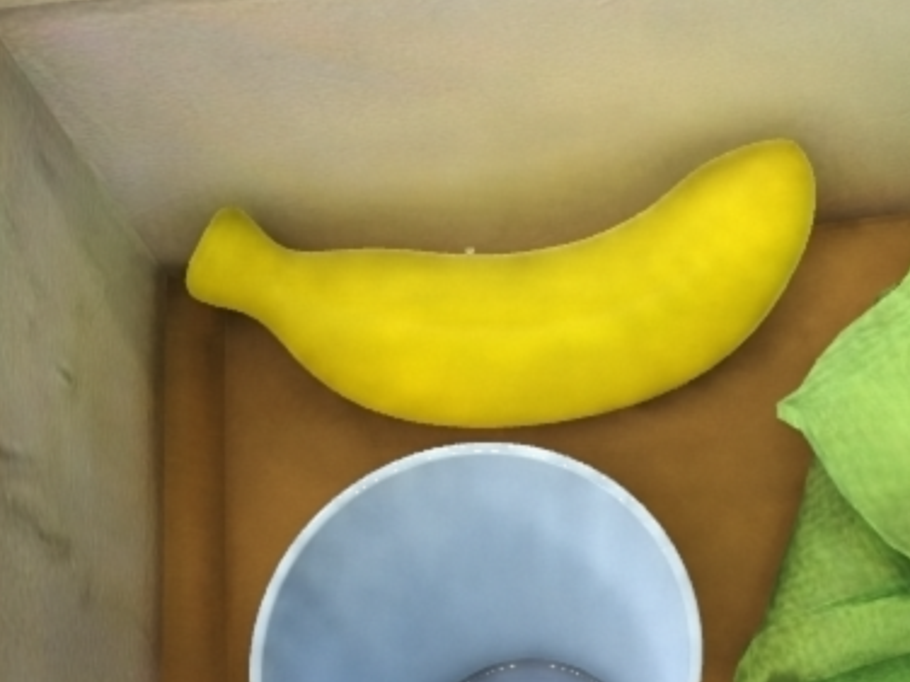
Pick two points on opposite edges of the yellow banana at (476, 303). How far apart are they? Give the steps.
Physical size ≈ 8.3 cm
Endpoints: (271, 329), (795, 265)
Apparent size = sqrt((795 - 271)^2 + (329 - 265)^2) = 528 px
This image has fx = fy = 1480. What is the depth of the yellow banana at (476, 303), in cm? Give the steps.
Distance = focal length * physical size / apparent size = 1480 * 8.3 / 528 = 23.3 cm
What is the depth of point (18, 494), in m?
0.171
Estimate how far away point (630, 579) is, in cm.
17.9
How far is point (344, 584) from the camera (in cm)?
17.6
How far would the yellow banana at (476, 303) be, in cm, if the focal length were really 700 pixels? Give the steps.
Distance = focal length * physical size / apparent size = 700 * 8.3 / 528 = 11.0 cm
